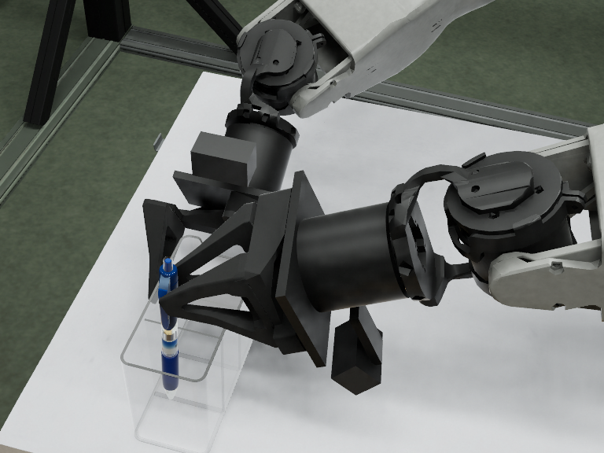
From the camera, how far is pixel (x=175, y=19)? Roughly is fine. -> 226 centimeters
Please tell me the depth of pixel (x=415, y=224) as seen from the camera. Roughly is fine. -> 52 centimeters
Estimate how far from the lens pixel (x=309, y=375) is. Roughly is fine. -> 73 centimeters
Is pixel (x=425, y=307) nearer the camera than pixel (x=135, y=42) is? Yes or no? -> yes
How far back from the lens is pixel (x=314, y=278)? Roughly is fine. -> 51 centimeters
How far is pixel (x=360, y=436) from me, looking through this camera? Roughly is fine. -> 69 centimeters
